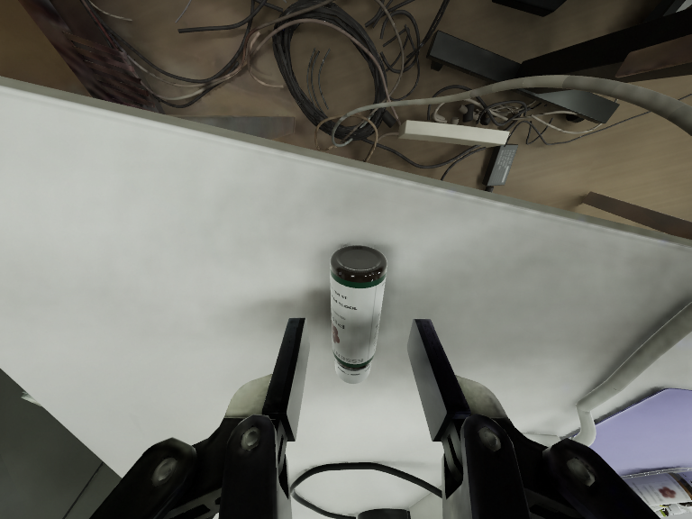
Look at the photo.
Q1. How far from the camera would you say the black power cord seen at (332,465) is, in cm?
A1. 25.8 centimetres

Q2. Tell me if pixel (458,260) is beyond 4.8 centimetres from the camera.
A2. Yes

Q3. Along the viewing direction, how far away is the power cable seen at (632,92), in cm?
A3. 14.4 centimetres

